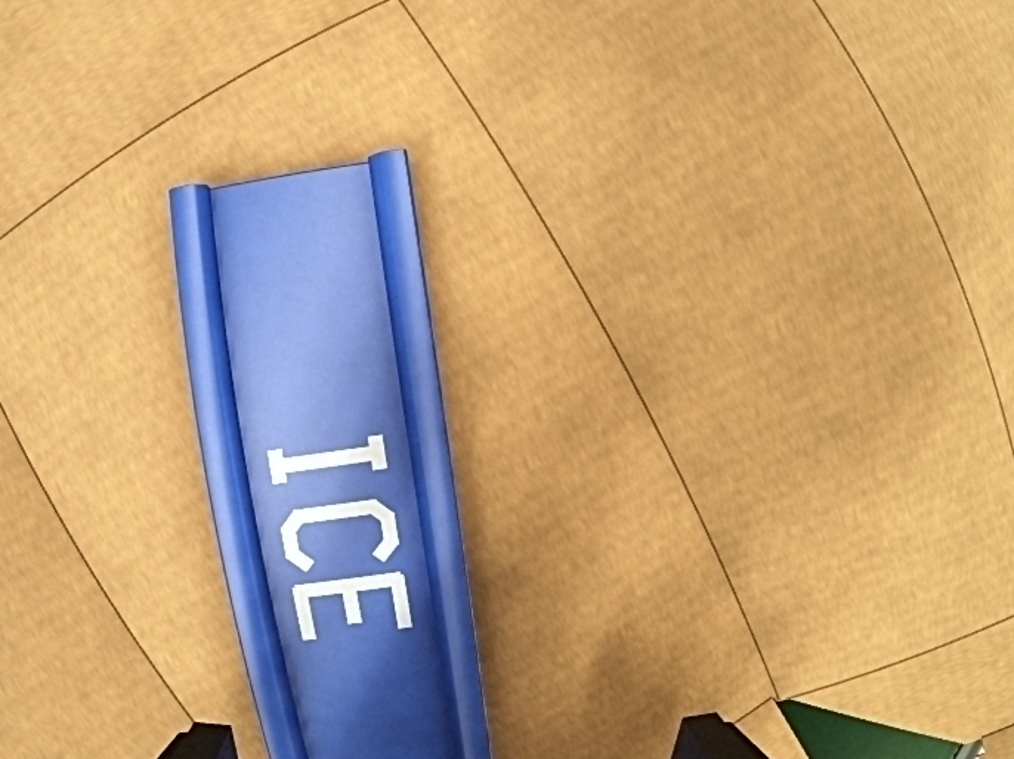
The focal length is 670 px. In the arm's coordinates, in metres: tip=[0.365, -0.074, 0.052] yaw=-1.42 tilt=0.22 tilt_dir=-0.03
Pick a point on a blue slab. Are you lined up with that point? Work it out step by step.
Blue slab: pixel (358, 507)
Spot straight below the gripper: (439, 633)
Offset right in the picture ≈ -0.020 m
Offset up in the picture ≈ 0.033 m
Picture right, in the arm's axes = (cos(yaw), sin(yaw)) = (cos(-1.42), sin(-1.42)) = (0.150, -0.989)
Picture up, in the arm's axes = (-sin(yaw), cos(yaw)) = (0.989, 0.150)
Move = offset right × picture right + offset up × picture up = -0.020 × (0.150, -0.989) + 0.033 × (0.989, 0.150) = (0.030, 0.025) m
Goal = tip + move = (0.365, -0.074) + (0.030, 0.025) = (0.395, -0.049) m
Distance to move = √(0.030² + 0.025²) = 0.039 m
Lined up (within 0.02 m)? 0.039 ≥ 0.02, so no
